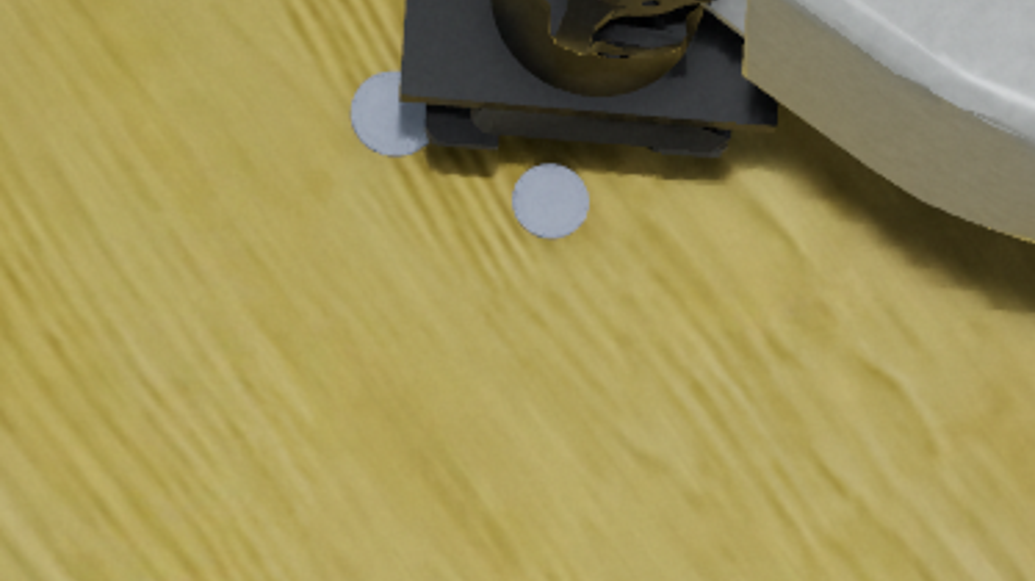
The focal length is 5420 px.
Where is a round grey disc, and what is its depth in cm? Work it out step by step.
Position in the image: (546, 203)
Opposite edges: (512, 200), (589, 200)
Size in pixels = 589 - 512 = 77 px
Physical size ≈ 2.2 cm
Depth = focal length · physical size / size in pixels = 5420 · 2.2 / 77 = 154.9 cm
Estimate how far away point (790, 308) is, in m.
1.561
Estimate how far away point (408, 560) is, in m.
1.525
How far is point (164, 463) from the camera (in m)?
1.523
